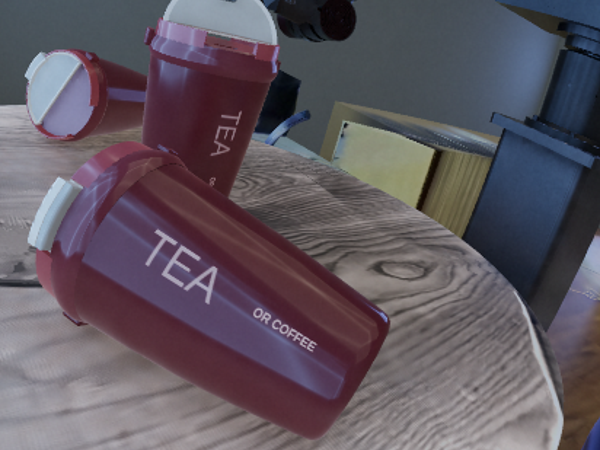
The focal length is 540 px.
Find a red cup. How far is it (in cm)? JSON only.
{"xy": [274, 325], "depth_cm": 18.6}
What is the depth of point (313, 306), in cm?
19.0
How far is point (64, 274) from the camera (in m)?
0.20
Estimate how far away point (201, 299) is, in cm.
19.0
